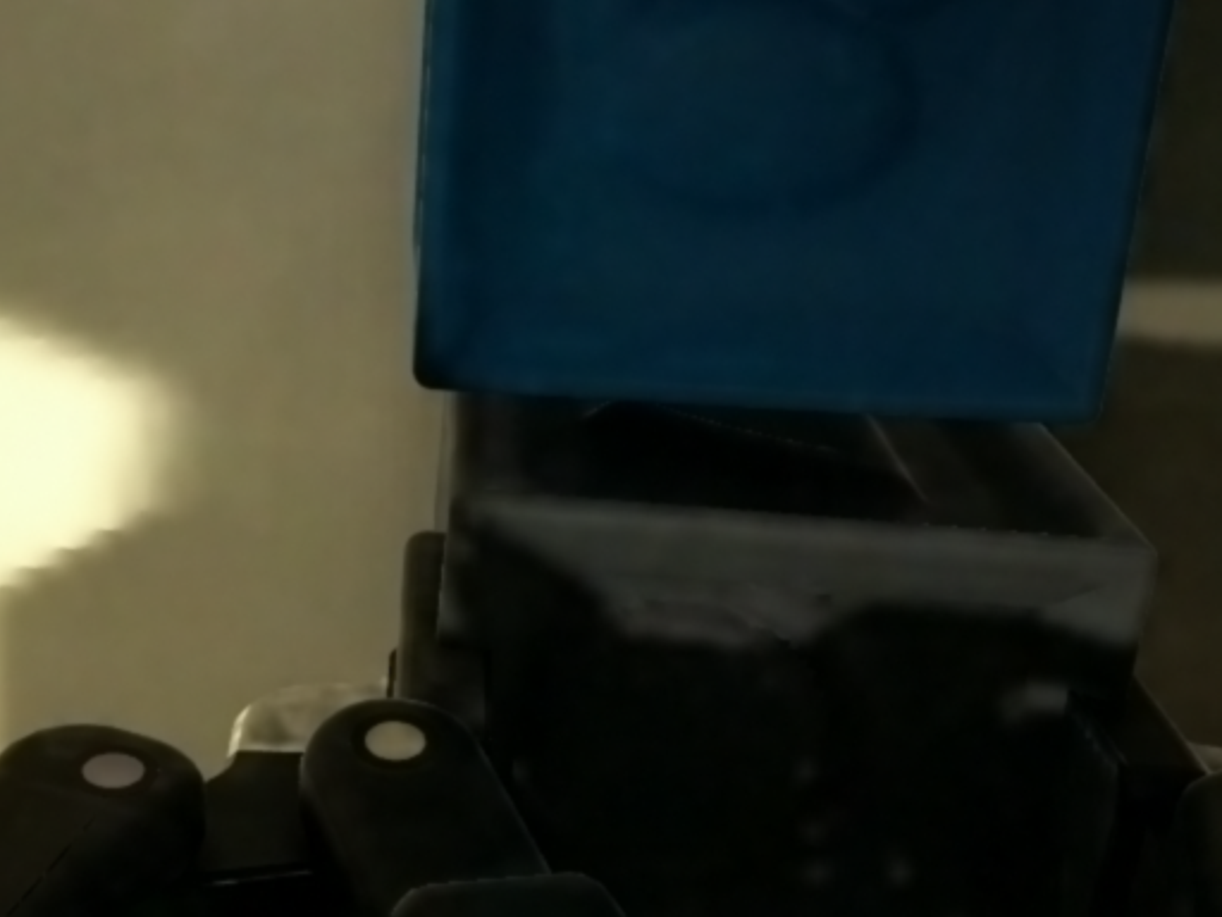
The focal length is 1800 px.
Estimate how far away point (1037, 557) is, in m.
0.135
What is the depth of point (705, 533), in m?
0.135
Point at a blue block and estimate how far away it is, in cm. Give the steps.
Location: (702, 132)
Endpoints: (424, 9), (1166, 50)
Span in pixels = √((1166 - 424)² + (50 - 9)²) = 743 px
True span ≈ 5.4 cm
Depth = focal length × true span / span in pixels = 1800 × 5.4 / 743 = 13.1 cm
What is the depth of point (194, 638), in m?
0.207
